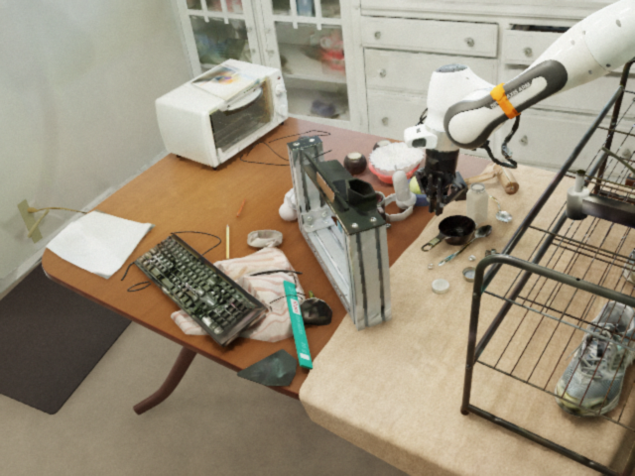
Between the black shoe rack at pixel (x=505, y=259) and the black keyboard at pixel (x=192, y=295), how much farther out is the latter? -> 1.9 feet
Between the spot at pixel (x=467, y=355) and the spot at pixel (x=302, y=190), how much farther out is the latter? -> 1.7 feet
Between the spot at pixel (x=554, y=305) and the white toaster oven at pixel (x=264, y=105), how much farther out is the latter? -> 2.3 feet
Between the white paper at pixel (x=98, y=241) and the spot at pixel (x=375, y=105), how much farther out is the latter? -> 5.0 feet
Between the spot at pixel (x=358, y=233) and the spot at pixel (x=168, y=282), how much farther out is the latter? -> 1.1 feet
depth from camera for the spot at pixel (x=275, y=397) -> 7.6 feet
